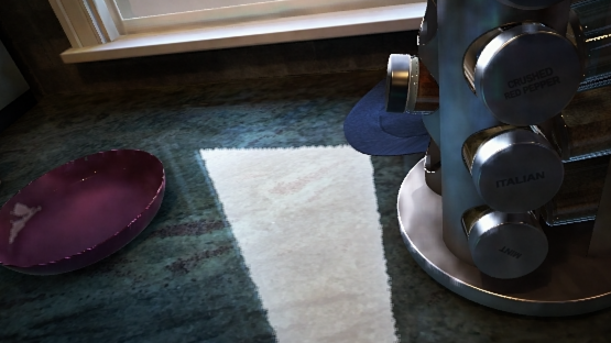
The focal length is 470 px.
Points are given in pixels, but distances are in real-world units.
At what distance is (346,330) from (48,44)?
0.698 m

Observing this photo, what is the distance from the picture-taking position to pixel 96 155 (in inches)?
22.31

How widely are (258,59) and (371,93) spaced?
19.0 centimetres

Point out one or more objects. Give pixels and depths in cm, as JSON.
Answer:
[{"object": "spice jar", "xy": [508, 156], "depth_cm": 23.8}, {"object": "purple plate", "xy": [43, 211], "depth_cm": 53.5}]

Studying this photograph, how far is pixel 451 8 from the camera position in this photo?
0.233 metres

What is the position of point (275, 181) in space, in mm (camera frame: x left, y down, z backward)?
(32, 11, -499)

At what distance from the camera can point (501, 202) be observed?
0.251 m

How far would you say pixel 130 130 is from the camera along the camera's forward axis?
66.3 cm

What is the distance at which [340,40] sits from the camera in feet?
2.128

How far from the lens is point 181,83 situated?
0.756 meters

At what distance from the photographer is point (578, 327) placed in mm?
305

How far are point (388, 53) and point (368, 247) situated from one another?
1.123ft

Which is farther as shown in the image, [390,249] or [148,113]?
[148,113]

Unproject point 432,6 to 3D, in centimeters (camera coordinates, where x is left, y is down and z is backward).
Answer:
(-9.3, -12.2, -34.2)

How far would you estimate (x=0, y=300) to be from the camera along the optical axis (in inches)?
17.12

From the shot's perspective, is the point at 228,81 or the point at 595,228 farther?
the point at 228,81

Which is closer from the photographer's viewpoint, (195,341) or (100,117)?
(195,341)

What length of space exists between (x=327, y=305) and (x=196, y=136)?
333mm
